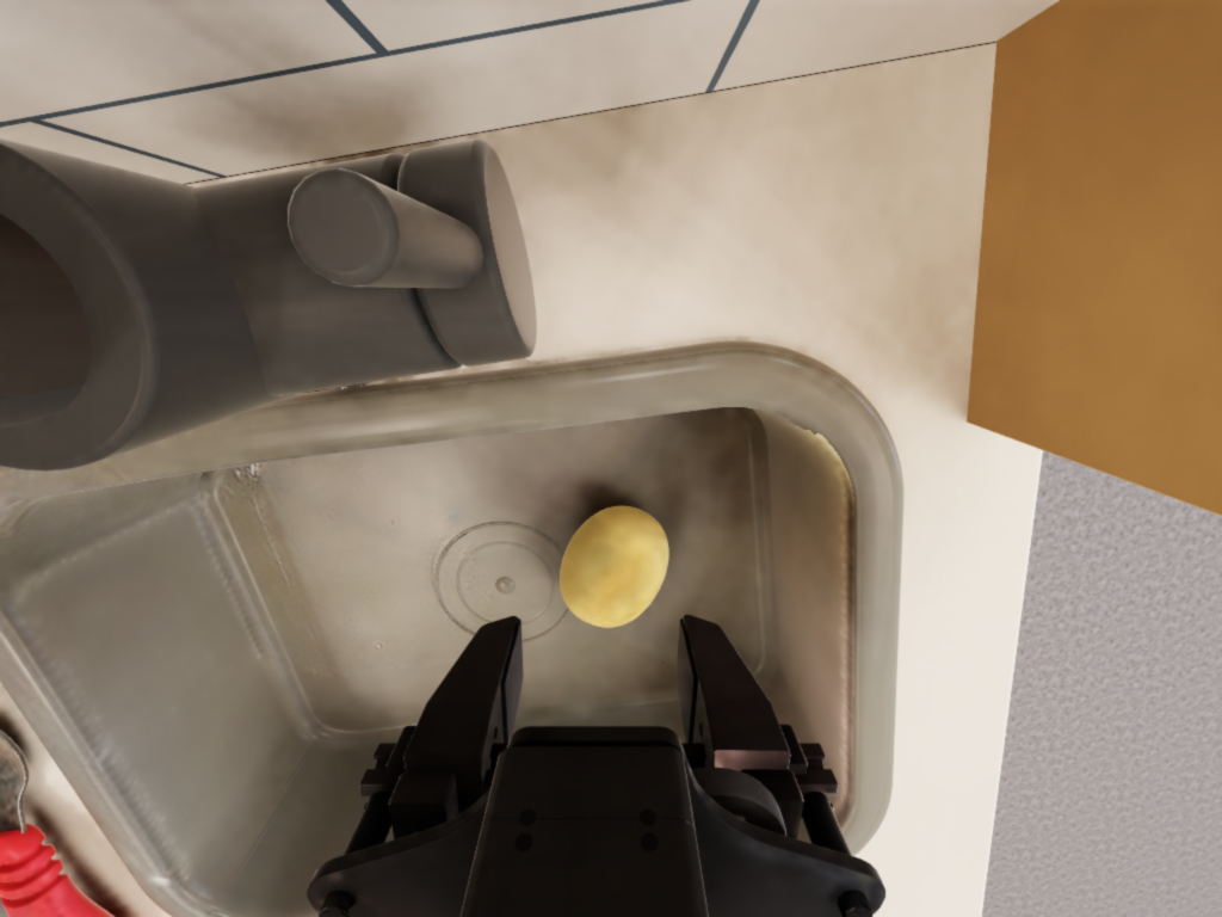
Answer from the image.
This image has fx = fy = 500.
Q1. What's the grasp width for the yellow potato at pixel (x=615, y=561) in mm? Answer in a sentence.
A1. The yellow potato at pixel (x=615, y=561) measures 36 mm across.

Q2. depth from camera for the yellow potato at pixel (x=615, y=561)
Measure in mm. Answer in a sentence.
A2. The range from the camera to the yellow potato at pixel (x=615, y=561) is 166 mm.

Q3. Tell me the distance between the camera and the tap lever at pixel (x=356, y=228). Measure in mm. Answer in a sentence.
A3. The distance between the camera and the tap lever at pixel (x=356, y=228) comes out to 34 mm.

